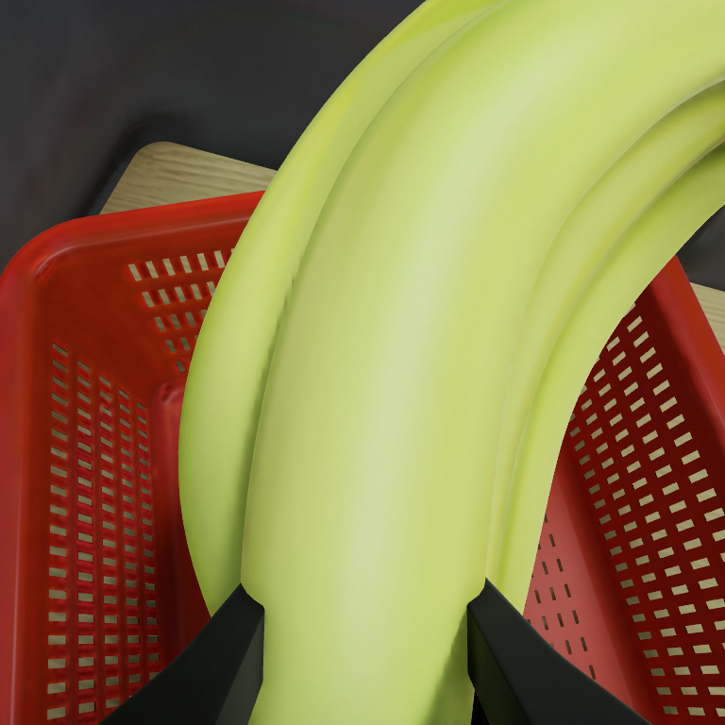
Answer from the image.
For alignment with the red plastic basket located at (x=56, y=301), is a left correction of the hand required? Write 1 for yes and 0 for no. 1
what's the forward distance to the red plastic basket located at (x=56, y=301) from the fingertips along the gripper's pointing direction 16.9 centimeters
